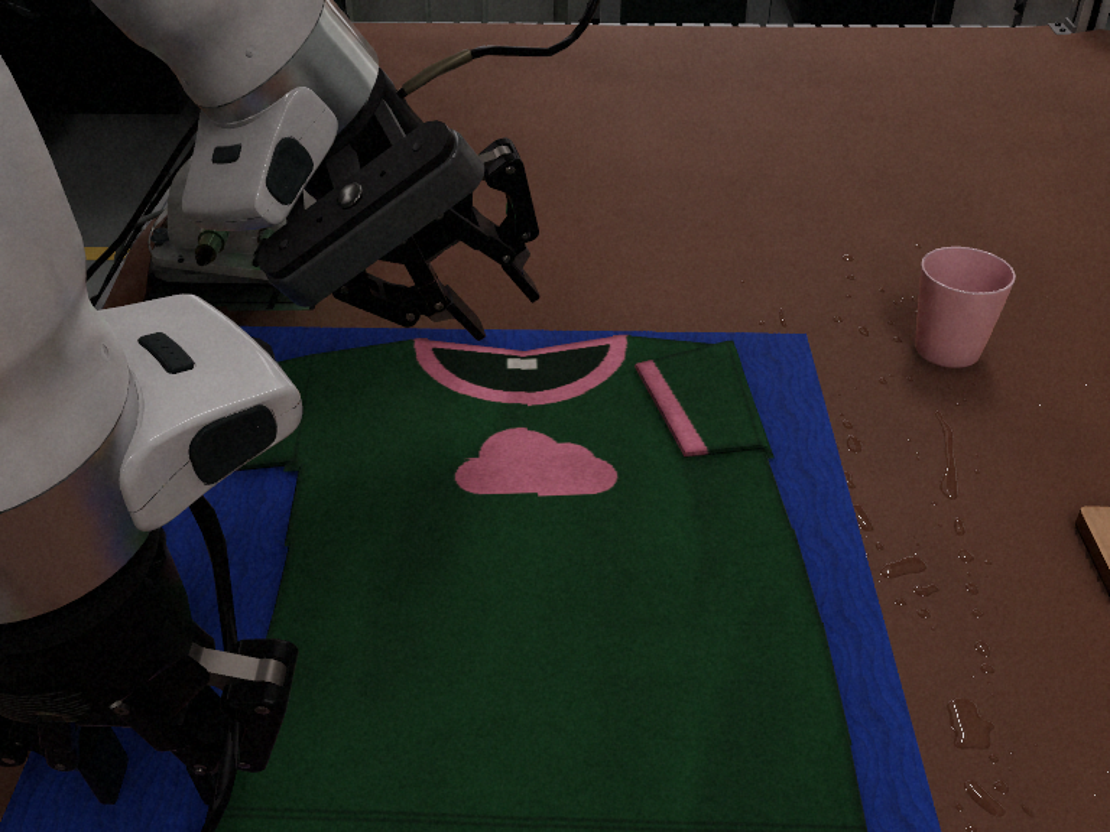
the pink cup actual length = 0.11 m
width of the pink cup = 0.07 m
